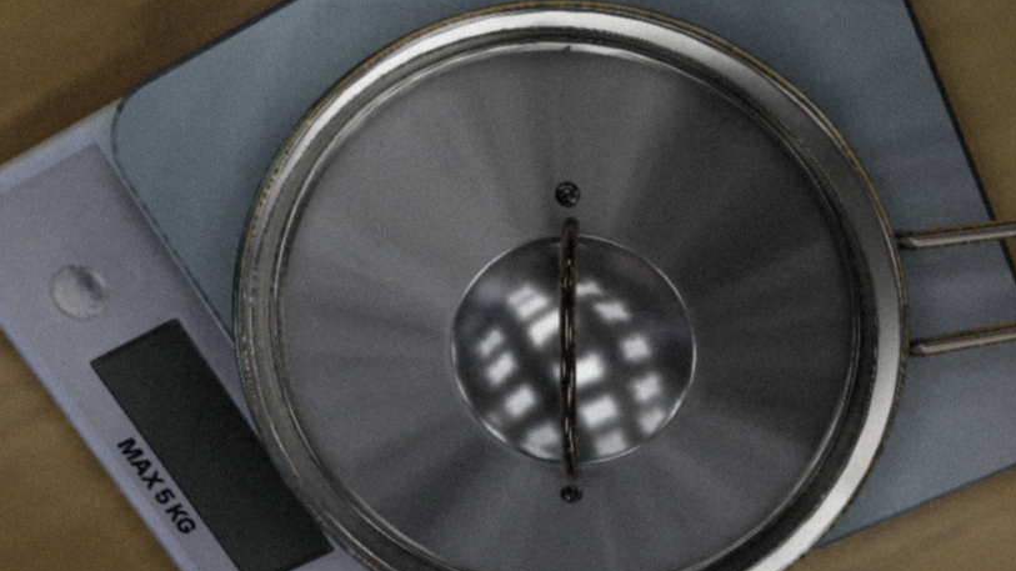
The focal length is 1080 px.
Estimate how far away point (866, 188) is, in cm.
18.2
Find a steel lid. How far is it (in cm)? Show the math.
Location: (555, 317)
Opposite edges: (239, 319), (908, 319)
Apparent size = 908 - 239 = 669 px
Actual size ~ 12.0 cm
Distance = focal length * actual size / apparent size = 1080 * 12.0 / 669 = 19.4 cm
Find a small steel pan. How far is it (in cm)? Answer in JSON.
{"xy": [937, 241], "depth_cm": 18.8}
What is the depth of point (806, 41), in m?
0.200
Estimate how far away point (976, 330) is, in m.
0.194
